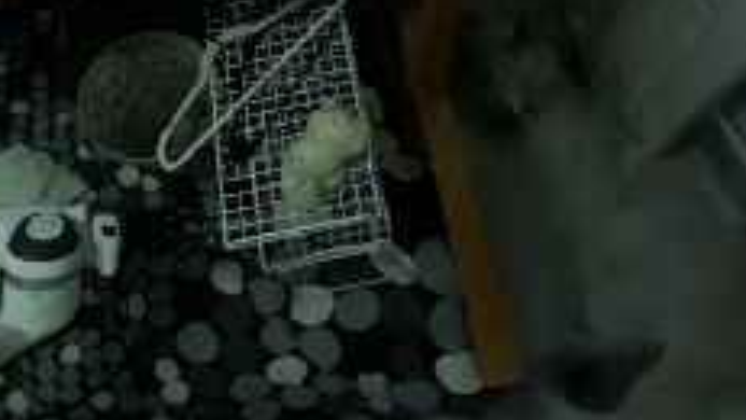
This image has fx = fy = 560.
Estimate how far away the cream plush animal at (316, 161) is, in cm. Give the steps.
True size ~ 15.8 cm
Opposite edges: (288, 200), (351, 116)
Size in the image = sqrt((351 - 288)**2 + (200 - 116)**2) = 105 px
Distance = focal length * true size / size in the image = 560 * 15.8 / 105 = 84.3 cm
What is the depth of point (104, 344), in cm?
114.3
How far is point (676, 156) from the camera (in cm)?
213.7
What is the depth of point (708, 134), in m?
2.117
